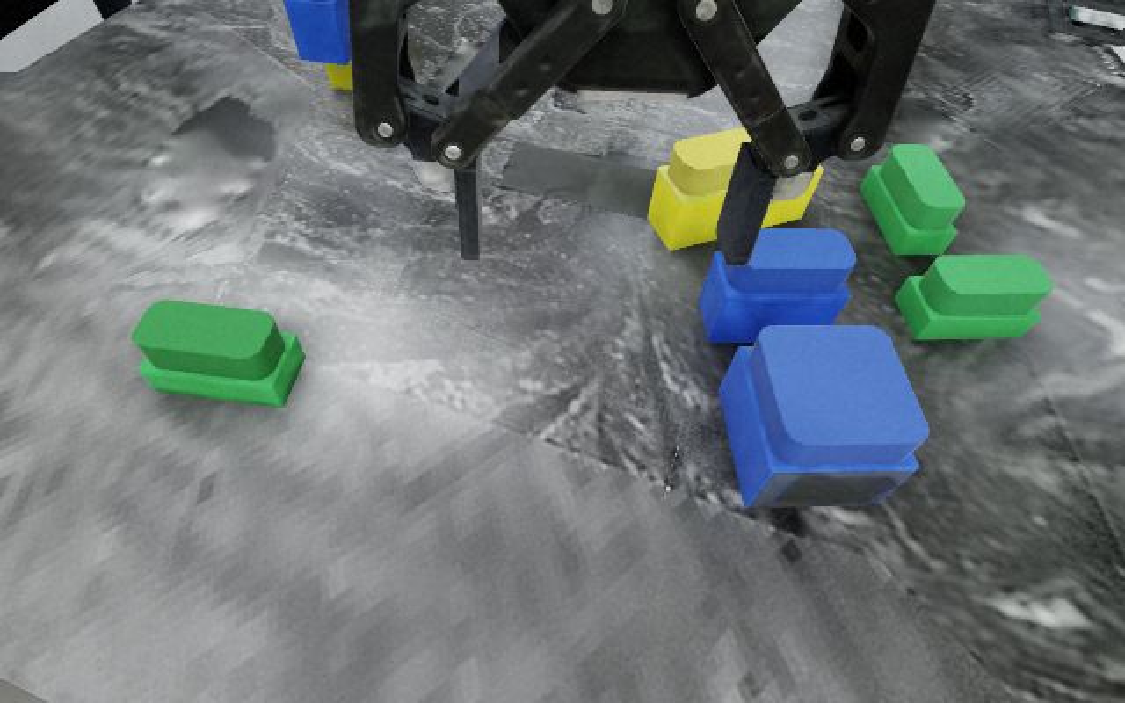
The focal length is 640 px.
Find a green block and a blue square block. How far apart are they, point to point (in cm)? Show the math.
Green block: at (227, 362), depth ~ 28.1 cm
Blue square block: at (784, 403), depth ~ 25.6 cm
Offset in the image plane ~ 23.6 cm
Depth offset = 28.1 - 25.6 = 2.5 cm
Total distance = sqrt(offset in the image plane**2 + depth offset**2) = sqrt(23.6**2 + 2.5**2) = 23.7 cm
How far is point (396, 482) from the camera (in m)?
0.287
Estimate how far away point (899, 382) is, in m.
0.265
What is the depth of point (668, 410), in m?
0.317
